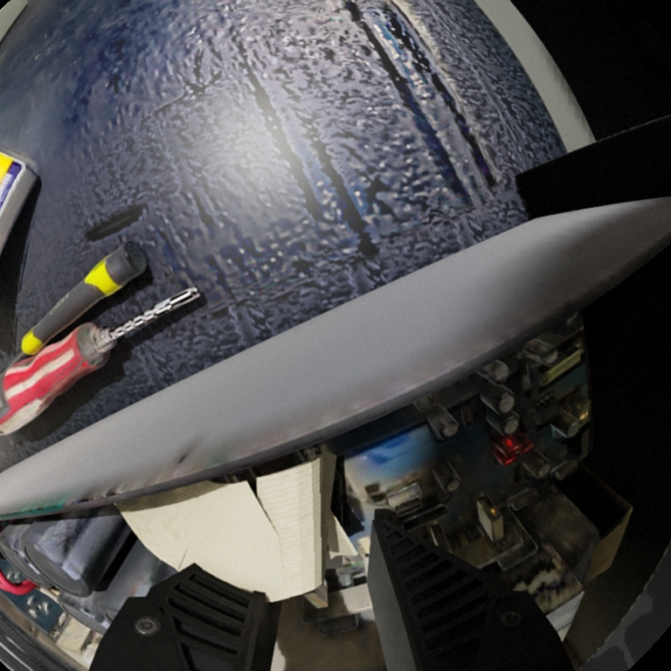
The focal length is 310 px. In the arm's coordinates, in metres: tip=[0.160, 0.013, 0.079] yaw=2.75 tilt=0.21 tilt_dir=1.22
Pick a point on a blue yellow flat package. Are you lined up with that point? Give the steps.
Blue yellow flat package: at (0, 203)
Going straight down, the gripper lands at: (325, 537)
Offset right in the image ≈ -0.160 m
Offset up in the image ≈ 0.132 m
Image right, in the arm's axes = (cos(yaw), sin(yaw)) = (cos(2.75), sin(2.75)) = (-0.924, 0.382)
Image up, in the arm's axes = (-sin(yaw), cos(yaw)) = (-0.382, -0.924)
Move = offset right × image right + offset up × image up = -0.160 × (-0.924, 0.382) + 0.132 × (-0.382, -0.924) = (0.097, -0.183) m
New position = tip + move = (0.160, 0.013) + (0.097, -0.183) = (0.257, -0.170) m
Distance to move = √(0.097² + (-0.183)²) = 0.207 m
Lined up (within 0.02 m)? 0.207 ≥ 0.02, so no
